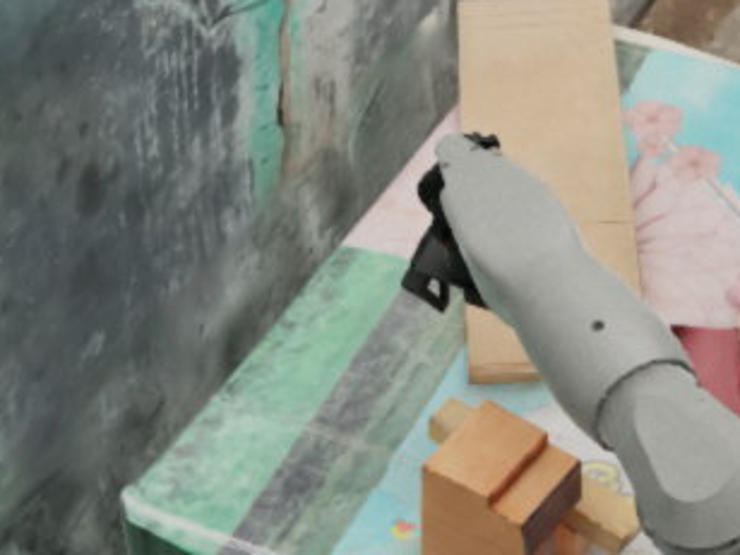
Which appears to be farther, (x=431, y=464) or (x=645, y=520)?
(x=431, y=464)

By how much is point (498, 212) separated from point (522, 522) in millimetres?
261

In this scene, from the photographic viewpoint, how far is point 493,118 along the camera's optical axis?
245.9 centimetres

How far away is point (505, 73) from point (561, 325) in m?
0.829

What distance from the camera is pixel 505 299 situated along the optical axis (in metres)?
1.803

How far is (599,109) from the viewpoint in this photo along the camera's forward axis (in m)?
2.461

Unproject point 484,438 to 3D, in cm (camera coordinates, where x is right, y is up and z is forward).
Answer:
(9.8, -13.9, 190.4)

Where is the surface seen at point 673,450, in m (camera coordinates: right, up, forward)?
(0.221, -0.125, 1.609)

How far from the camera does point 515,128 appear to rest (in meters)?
2.445

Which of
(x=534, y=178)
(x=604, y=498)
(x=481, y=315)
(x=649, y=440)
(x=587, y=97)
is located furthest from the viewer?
(x=587, y=97)

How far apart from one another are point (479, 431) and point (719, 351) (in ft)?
1.244

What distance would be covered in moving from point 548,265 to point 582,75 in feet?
2.509

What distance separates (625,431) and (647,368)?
62 millimetres

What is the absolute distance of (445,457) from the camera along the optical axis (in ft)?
6.203

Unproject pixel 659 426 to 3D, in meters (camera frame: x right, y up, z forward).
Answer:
(0.213, -0.109, 1.627)

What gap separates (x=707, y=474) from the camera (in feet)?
5.200

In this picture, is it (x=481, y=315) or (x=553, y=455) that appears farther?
(x=481, y=315)

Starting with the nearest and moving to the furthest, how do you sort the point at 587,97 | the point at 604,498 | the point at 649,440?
the point at 649,440, the point at 604,498, the point at 587,97

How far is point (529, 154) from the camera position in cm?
241.1

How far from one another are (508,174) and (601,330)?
0.207 meters

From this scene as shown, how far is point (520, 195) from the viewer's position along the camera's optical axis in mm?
1839

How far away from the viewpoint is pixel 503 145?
95.48 inches

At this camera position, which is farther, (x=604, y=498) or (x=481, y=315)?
(x=481, y=315)
